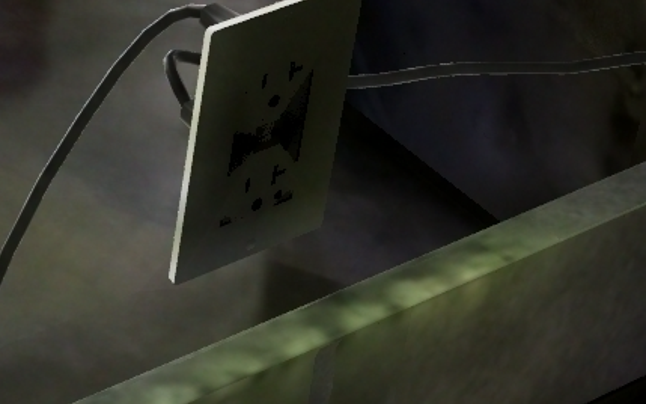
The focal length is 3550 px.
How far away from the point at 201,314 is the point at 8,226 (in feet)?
0.322

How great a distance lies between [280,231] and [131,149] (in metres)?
0.336

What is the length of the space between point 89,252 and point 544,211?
0.219m

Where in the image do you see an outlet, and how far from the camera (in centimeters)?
[268, 166], 125.5 centimeters

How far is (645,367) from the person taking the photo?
1516 mm

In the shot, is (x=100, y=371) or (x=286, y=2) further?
(x=100, y=371)

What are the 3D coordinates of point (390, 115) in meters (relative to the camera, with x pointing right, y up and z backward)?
(0.031, 0.040, -1.621)

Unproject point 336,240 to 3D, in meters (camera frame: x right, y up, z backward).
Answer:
(0.006, -0.017, -1.572)

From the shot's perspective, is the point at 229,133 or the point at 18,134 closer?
the point at 229,133

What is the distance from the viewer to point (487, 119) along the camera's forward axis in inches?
61.76

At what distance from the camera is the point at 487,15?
1.550 meters

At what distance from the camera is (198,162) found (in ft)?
4.021

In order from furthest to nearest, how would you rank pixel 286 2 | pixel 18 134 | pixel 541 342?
pixel 18 134 > pixel 541 342 > pixel 286 2

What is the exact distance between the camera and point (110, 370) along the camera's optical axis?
1471 mm

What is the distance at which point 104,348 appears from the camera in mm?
1482

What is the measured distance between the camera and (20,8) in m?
1.693

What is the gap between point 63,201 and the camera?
156.7cm

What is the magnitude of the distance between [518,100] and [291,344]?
255 mm
